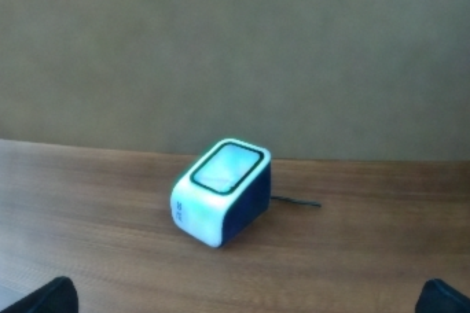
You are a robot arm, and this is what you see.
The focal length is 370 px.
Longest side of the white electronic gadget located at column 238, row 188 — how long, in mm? about 143 millimeters
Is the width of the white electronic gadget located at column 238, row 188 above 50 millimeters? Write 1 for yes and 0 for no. 1
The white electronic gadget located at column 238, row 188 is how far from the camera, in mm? about 423 millimeters
